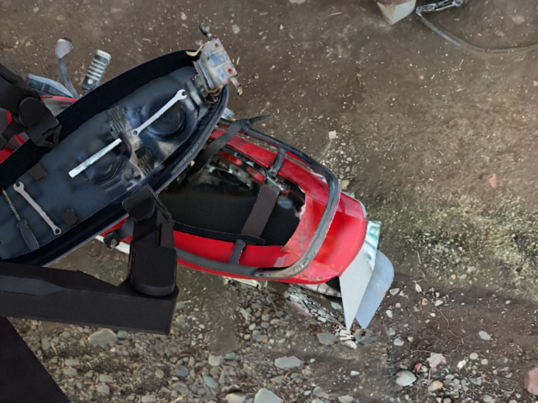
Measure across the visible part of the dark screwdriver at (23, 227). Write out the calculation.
Physical size ≈ 15.0 cm
Edges: (2, 190), (36, 250)
Size in pixels = √((36 - 2)² + (250 - 190)²) = 69 px
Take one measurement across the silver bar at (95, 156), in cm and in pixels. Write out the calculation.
Physical size ≈ 13.4 cm
Edges: (70, 175), (120, 139)
Size in pixels = √((120 - 70)² + (175 - 139)²) = 62 px
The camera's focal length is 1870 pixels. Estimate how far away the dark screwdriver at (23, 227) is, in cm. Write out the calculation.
Depth = focal length · physical size / size in pixels = 1870 · 15.0 / 69 = 406.5 cm
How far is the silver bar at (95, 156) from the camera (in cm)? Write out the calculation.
Depth = focal length · physical size / size in pixels = 1870 · 13.4 / 62 = 404.2 cm
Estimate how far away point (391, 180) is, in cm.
471.7
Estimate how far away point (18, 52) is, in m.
4.905
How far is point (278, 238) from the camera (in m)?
3.917
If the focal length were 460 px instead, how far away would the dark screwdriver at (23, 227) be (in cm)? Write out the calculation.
Depth = focal length · physical size / size in pixels = 460 · 15.0 / 69 = 100.0 cm
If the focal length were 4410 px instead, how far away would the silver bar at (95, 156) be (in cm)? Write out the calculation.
Depth = focal length · physical size / size in pixels = 4410 · 13.4 / 62 = 953.1 cm
